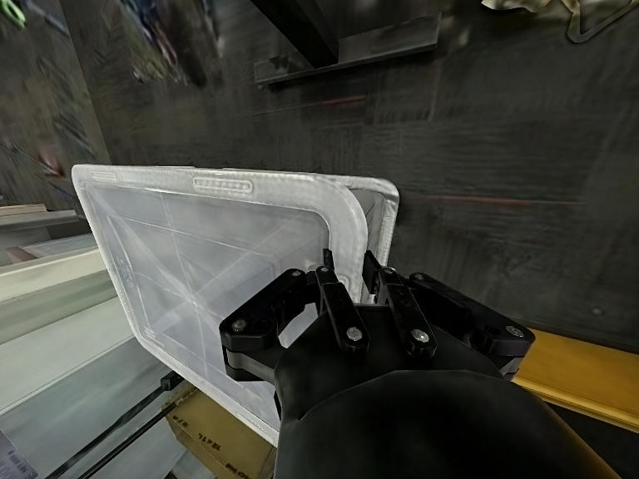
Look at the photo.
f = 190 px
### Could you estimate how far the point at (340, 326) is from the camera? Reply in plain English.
The point at (340, 326) is at a depth of 7.6 cm.

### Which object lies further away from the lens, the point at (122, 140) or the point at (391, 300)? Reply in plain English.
Of the point at (122, 140) and the point at (391, 300), the camera is farther from the point at (122, 140).

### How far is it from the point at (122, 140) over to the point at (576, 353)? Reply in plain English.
The vector from the point at (122, 140) to the point at (576, 353) has a length of 250.0 cm.

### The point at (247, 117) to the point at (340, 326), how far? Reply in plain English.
The segment joining the point at (247, 117) and the point at (340, 326) has a length of 105.1 cm.

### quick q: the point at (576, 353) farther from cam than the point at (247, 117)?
no

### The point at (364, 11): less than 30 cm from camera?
no

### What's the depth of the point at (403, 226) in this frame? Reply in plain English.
Looking through the camera, the point at (403, 226) is about 72.9 cm away.

